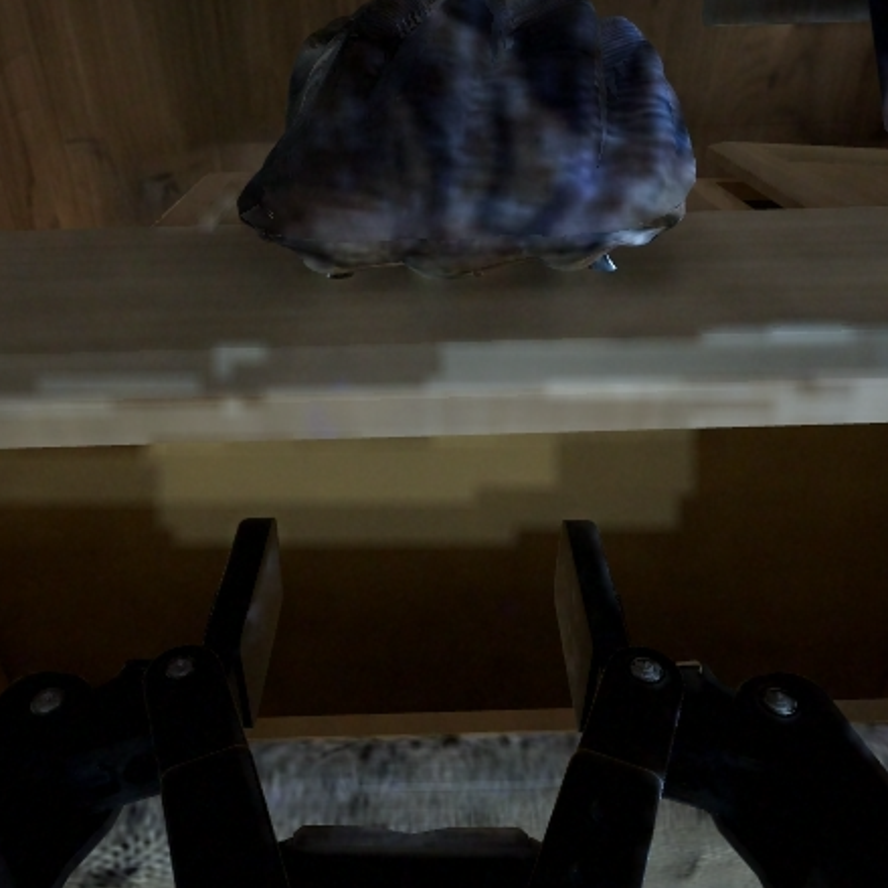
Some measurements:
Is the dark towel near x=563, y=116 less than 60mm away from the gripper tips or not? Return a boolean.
false
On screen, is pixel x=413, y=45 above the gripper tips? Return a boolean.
true
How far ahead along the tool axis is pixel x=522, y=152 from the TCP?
2.9in
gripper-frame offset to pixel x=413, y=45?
left 0.1in / up 3.5in / forward 4.1in
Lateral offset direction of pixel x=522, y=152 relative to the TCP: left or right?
right
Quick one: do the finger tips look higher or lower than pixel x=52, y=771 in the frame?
higher
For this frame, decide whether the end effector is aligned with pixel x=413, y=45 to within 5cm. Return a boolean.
false
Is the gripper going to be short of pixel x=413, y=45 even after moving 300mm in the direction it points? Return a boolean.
false
